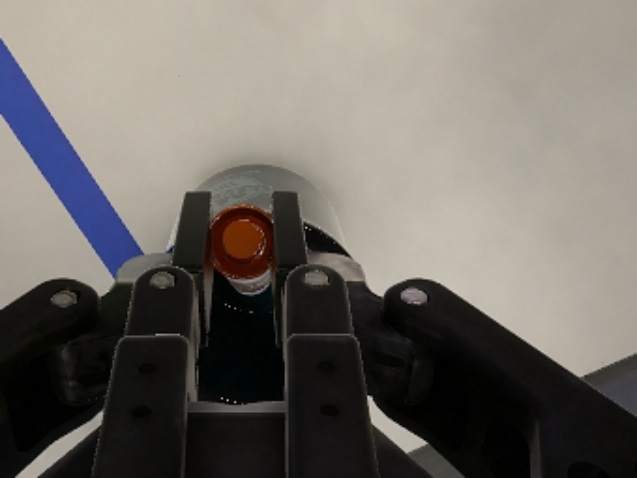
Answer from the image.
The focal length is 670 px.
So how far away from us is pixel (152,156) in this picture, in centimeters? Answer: 36.0
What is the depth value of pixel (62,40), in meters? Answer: 0.330
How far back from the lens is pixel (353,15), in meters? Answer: 0.341
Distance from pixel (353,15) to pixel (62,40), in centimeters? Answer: 15.1
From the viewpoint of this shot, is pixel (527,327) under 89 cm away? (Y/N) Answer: Y.
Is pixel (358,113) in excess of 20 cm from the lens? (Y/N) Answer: Y.
